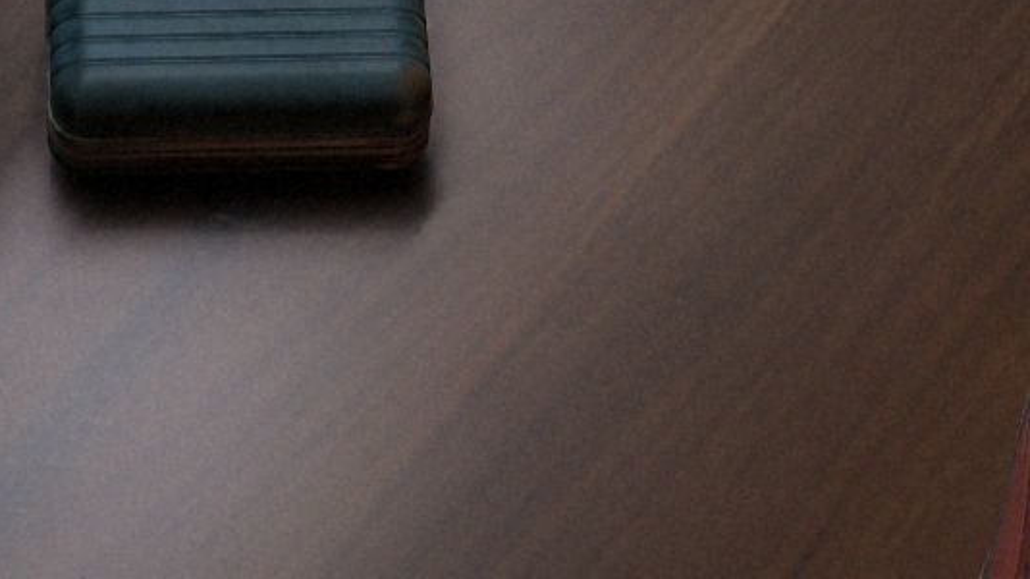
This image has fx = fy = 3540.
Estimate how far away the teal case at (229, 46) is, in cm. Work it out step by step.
Real span ~ 11.8 cm
Endpoints: (46, 50), (427, 42)
Span in pixels = sqrt((427 - 46)**2 + (50 - 42)**2) = 381 px
Distance from the camera = focal length * real span / span in pixels = 3540 * 11.8 / 381 = 109.6 cm
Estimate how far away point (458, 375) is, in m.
1.084
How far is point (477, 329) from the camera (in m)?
1.093
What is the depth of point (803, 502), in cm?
106.4
